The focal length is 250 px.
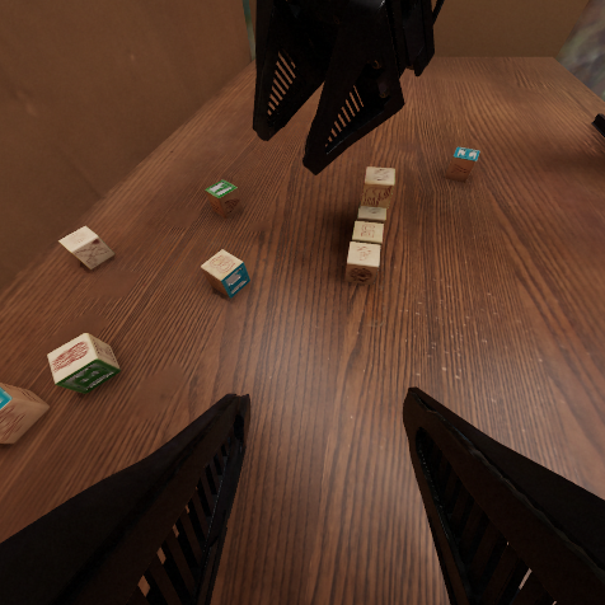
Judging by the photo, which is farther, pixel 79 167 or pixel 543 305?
pixel 79 167

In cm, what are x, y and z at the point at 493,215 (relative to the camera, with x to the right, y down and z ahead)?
(23.8, -10.8, 30.0)

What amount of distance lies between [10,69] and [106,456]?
395mm

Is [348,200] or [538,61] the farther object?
[538,61]

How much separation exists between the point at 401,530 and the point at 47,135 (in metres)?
0.516

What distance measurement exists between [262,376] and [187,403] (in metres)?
0.061

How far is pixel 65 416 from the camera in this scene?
0.199 meters

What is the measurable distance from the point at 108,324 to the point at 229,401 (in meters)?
0.233

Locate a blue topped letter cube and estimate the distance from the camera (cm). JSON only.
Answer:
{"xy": [6, 423], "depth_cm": 18.1}

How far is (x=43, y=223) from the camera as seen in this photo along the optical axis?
31.2cm

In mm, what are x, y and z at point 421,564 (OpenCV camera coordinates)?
(69, 150, 140)

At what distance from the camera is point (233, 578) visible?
5.62 inches

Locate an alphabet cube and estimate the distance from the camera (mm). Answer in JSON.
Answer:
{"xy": [89, 361], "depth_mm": 191}

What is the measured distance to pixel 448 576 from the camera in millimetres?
63

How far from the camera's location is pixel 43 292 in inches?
10.70

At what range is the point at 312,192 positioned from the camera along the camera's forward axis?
1.140 feet

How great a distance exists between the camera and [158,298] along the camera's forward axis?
25.9cm

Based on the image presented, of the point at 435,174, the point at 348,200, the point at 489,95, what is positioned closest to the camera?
the point at 348,200

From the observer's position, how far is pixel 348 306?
0.784ft
